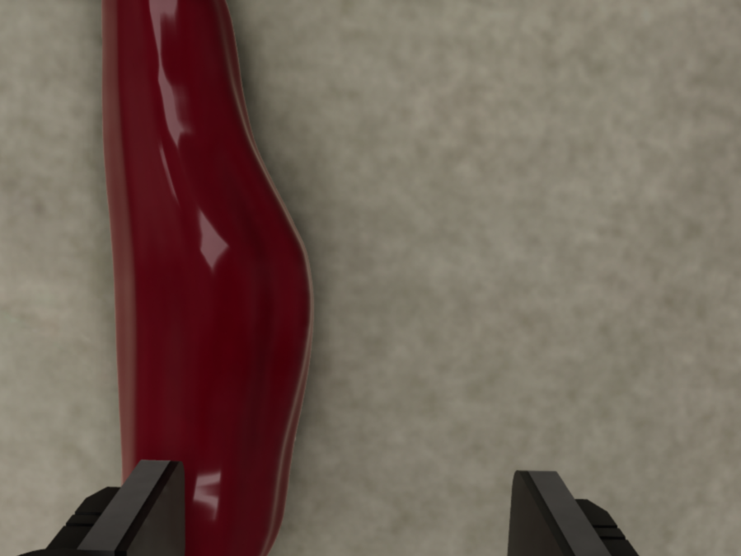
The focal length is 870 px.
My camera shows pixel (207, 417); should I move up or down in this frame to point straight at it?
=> up
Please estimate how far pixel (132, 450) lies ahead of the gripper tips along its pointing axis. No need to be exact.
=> 3 cm
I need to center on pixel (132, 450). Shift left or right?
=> left
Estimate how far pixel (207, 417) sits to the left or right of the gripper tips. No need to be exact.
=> 3 cm left
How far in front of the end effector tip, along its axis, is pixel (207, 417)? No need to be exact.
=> 2 cm
